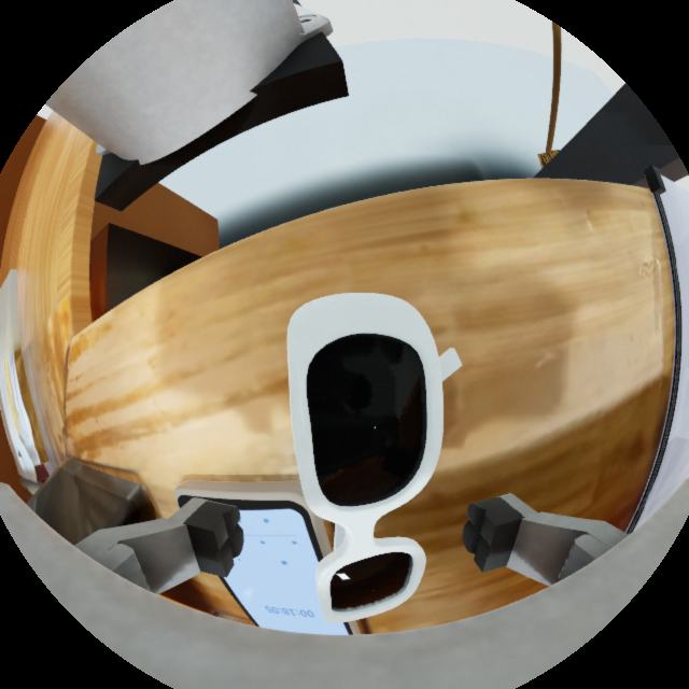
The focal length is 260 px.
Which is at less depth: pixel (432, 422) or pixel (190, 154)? Pixel (432, 422) is nearer the lens.
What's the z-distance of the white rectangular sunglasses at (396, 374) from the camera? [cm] Approximately 7.8 cm.
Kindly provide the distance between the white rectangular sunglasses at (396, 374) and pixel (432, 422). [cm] ~2.0 cm
